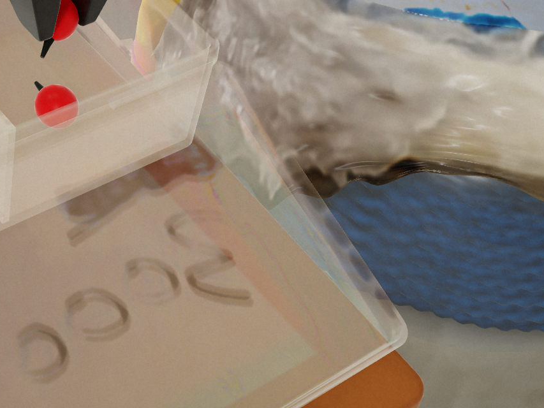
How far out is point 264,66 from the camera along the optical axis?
42.9cm

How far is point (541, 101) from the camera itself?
1.311ft

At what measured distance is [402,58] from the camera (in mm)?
407

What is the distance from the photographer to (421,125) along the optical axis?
1.320ft

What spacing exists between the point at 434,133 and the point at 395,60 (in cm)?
2.7

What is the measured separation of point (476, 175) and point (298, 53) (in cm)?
7.1

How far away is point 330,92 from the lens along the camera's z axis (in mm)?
414

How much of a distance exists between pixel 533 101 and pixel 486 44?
0.92 inches

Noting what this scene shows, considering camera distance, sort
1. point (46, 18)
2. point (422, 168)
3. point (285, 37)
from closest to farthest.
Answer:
point (46, 18)
point (422, 168)
point (285, 37)

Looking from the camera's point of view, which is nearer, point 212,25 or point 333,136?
point 333,136

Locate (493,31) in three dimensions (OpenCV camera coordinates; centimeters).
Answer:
(6.9, -5.4, 40.6)

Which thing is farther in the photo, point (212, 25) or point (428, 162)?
point (212, 25)

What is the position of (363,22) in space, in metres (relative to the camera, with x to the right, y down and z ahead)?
(0.029, -0.058, 0.415)

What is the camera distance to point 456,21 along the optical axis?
40.8 centimetres

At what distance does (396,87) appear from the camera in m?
0.407

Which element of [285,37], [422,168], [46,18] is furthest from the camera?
[285,37]

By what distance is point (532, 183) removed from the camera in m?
0.401

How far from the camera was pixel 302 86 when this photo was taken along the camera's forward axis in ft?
1.367

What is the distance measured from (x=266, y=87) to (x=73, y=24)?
9.3 cm

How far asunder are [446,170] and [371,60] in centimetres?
4.3

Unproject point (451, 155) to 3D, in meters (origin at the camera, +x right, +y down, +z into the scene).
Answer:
(0.055, -0.015, 0.401)

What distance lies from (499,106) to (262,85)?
79 mm
